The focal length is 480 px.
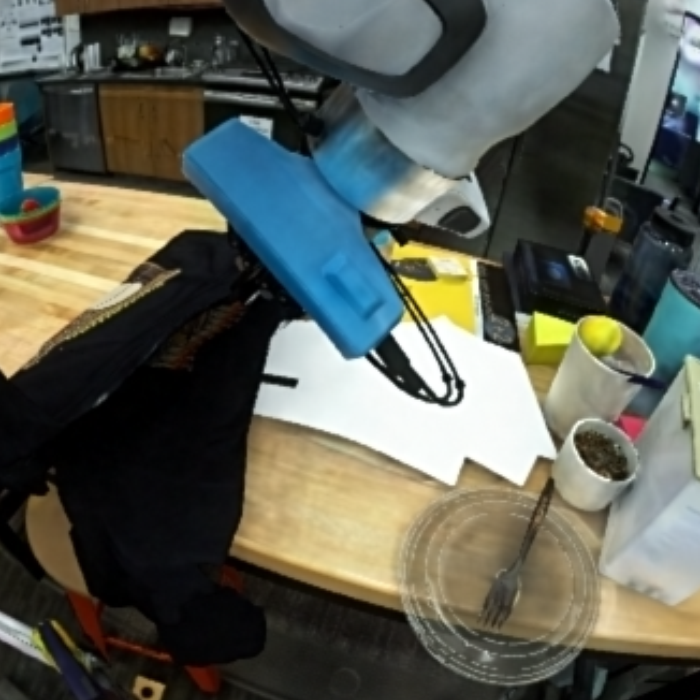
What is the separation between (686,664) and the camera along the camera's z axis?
392 millimetres

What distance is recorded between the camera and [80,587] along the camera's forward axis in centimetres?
56.3

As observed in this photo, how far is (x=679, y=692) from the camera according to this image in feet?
1.69

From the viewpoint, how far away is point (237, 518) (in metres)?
0.37

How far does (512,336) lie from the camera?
618mm

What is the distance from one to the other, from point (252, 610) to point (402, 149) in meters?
0.38

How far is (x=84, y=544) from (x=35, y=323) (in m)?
0.32

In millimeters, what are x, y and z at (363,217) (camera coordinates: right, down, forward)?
(9, -76, 269)

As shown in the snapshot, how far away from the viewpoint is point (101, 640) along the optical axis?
0.87 meters

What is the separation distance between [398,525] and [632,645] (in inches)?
10.47

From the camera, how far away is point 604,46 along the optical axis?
0.16 meters

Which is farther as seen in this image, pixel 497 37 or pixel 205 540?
pixel 205 540

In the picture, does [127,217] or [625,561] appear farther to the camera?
[127,217]

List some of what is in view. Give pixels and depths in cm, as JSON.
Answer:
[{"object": "clear plastic plate", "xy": [544, 628], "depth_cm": 32.9}]

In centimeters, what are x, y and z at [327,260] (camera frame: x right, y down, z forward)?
(-1.0, -4.3, 22.6)

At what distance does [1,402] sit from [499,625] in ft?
1.35

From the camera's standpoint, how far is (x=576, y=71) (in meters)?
0.17

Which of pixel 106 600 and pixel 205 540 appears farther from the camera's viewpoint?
pixel 106 600
